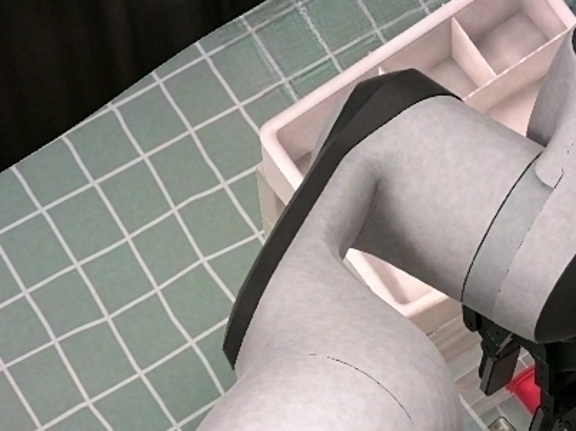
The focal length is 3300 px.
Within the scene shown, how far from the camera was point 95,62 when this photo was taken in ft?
9.531

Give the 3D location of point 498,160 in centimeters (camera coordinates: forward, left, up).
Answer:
(173.5, -11.1, 2.9)

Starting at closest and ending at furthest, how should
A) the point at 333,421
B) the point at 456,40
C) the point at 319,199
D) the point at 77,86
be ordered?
the point at 333,421 → the point at 319,199 → the point at 456,40 → the point at 77,86

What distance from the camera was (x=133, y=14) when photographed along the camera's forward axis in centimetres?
287.1

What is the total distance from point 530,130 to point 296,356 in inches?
12.57

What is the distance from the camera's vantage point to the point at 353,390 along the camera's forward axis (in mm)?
1513

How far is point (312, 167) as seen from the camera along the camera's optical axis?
171.2 centimetres

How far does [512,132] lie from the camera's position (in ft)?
5.773

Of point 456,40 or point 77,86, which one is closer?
point 456,40

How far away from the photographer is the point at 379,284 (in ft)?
6.675

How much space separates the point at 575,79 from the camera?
174.3 centimetres

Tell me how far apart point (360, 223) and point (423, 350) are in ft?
0.563

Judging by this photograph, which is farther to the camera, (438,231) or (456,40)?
(456,40)

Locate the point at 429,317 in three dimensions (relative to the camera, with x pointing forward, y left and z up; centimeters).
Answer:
(204.5, -8.8, -6.3)

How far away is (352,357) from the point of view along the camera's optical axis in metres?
1.534

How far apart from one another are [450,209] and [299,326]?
188mm

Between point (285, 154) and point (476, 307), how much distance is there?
13.07 inches

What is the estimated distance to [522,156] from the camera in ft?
5.709

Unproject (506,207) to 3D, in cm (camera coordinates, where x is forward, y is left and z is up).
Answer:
(172.4, -11.4, 0.4)

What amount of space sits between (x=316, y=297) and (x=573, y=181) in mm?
202

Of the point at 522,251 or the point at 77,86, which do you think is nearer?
the point at 522,251

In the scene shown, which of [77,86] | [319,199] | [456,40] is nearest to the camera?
[319,199]

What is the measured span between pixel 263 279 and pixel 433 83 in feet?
0.693
